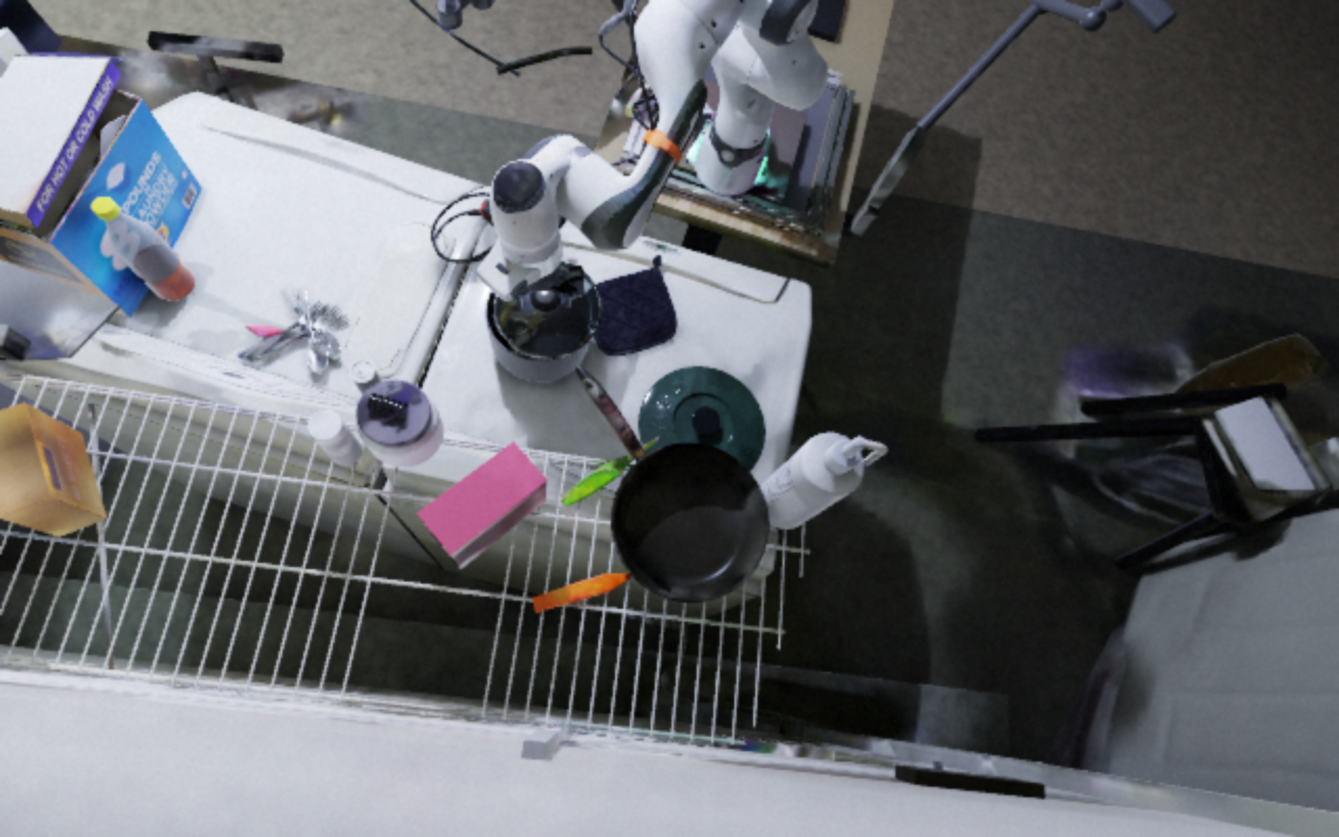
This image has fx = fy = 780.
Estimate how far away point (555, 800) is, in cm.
36.2
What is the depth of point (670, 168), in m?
1.066
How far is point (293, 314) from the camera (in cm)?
140.3
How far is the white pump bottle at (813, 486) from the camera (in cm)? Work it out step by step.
True size ≈ 7.4 cm
Edges: (790, 458), (830, 505)
Size in pixels = sqrt((830 - 790)^2 + (505 - 458)^2) = 62 px
Depth = focal length * true size / size in pixels = 780 * 7.4 / 62 = 93.1 cm
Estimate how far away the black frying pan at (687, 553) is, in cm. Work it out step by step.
True size ≈ 17.3 cm
Edges: (617, 489), (741, 462)
Size in pixels = sqrt((741 - 617)^2 + (489 - 462)^2) = 127 px
Depth = focal length * true size / size in pixels = 780 * 17.3 / 127 = 106.3 cm
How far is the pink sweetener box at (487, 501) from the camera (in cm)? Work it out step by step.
True size ≈ 14.1 cm
Edges: (438, 541), (534, 464)
Size in pixels = sqrt((534 - 438)^2 + (541 - 464)^2) = 123 px
Depth = focal length * true size / size in pixels = 780 * 14.1 / 123 = 89.4 cm
